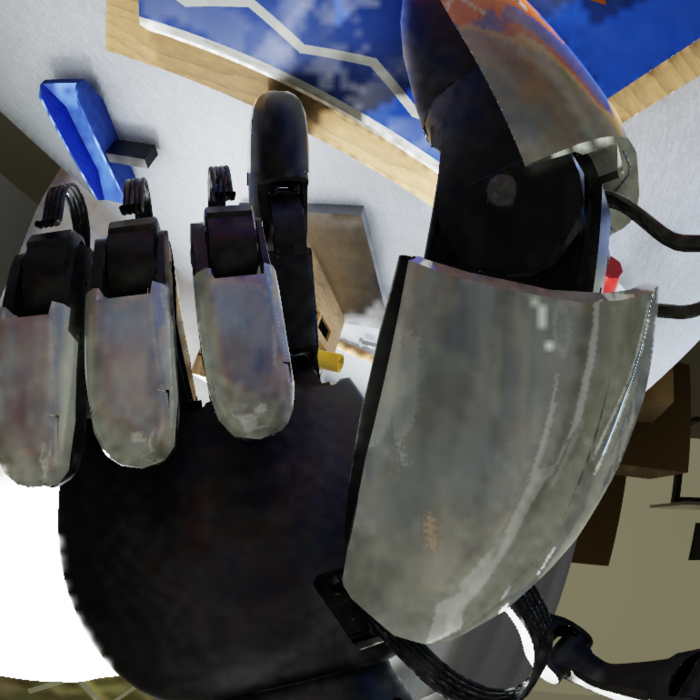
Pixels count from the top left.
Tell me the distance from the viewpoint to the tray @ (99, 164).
I'd say 25.4 centimeters.
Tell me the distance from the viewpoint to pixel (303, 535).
I'd say 7.3 centimeters.
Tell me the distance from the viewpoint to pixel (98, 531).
I'd say 6.2 centimeters.
